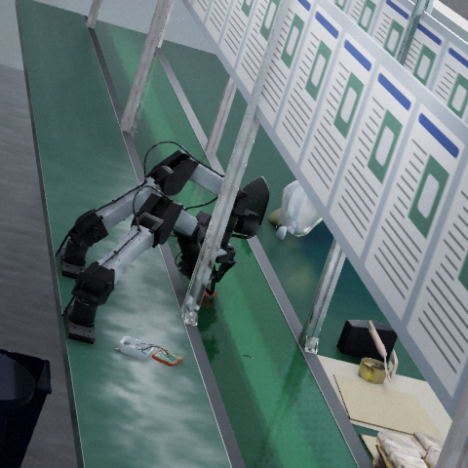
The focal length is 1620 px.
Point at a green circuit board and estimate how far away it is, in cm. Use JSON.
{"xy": [166, 361], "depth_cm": 411.0}
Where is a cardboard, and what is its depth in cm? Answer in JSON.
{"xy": [373, 413], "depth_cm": 425.7}
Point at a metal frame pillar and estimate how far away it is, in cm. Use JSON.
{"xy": [225, 208], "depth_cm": 441.9}
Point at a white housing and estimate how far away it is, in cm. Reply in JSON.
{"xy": [140, 354], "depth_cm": 407.9}
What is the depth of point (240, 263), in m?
5.169
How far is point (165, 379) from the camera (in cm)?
401.3
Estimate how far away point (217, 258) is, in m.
4.684
